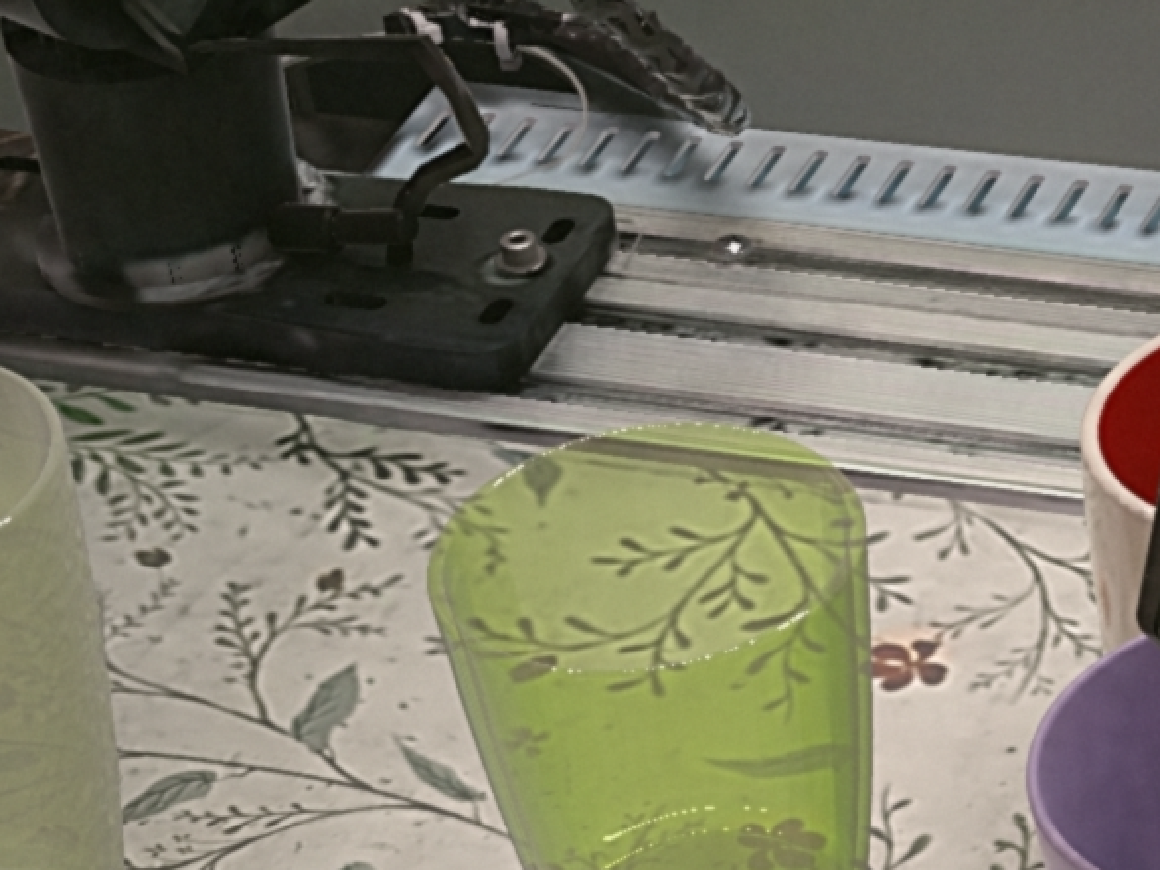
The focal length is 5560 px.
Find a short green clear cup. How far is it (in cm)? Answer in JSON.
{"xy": [672, 778], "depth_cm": 103.7}
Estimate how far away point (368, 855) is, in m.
1.140
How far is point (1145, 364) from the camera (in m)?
1.098
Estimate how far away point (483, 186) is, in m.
1.320
